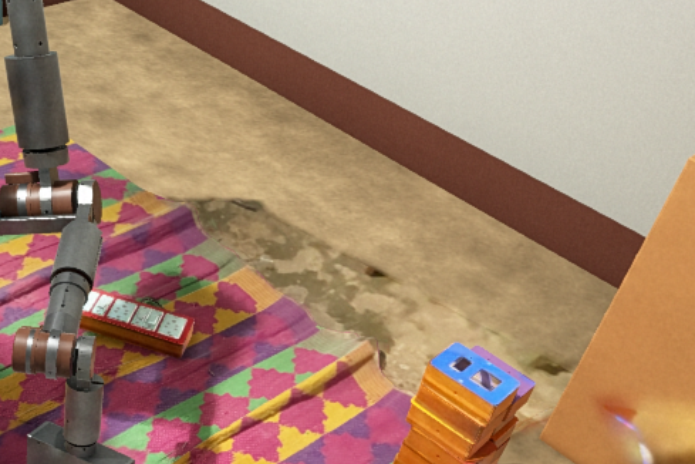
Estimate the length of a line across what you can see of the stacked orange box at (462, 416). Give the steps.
Actual size ≈ 11.9 cm
Edges: (418, 403), (496, 426)
Apparent size = √((496 − 418)² + (426 − 403)²) = 81 px
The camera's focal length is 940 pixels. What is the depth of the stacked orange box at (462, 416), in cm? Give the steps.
Distance from the camera = focal length × actual size ÷ apparent size = 940 × 11.9 ÷ 81 = 138.1 cm
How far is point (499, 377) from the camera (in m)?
1.379
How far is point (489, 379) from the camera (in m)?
1.408
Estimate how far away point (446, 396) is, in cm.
138.9
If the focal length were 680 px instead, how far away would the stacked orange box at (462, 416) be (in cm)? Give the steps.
Distance from the camera = focal length × actual size ÷ apparent size = 680 × 11.9 ÷ 81 = 99.9 cm
